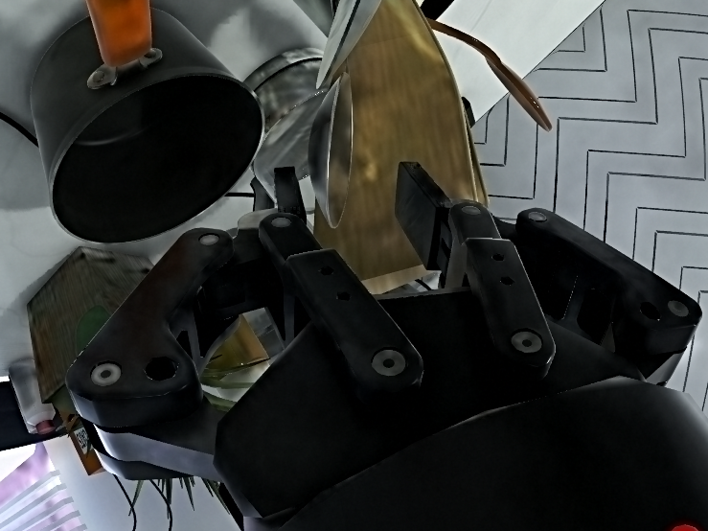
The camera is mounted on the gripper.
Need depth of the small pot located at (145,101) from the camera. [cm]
40.8
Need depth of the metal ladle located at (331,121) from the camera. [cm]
18.9
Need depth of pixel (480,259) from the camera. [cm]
10.8
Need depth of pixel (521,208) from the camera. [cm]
95.9
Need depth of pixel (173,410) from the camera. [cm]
8.0
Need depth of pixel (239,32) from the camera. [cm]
41.6
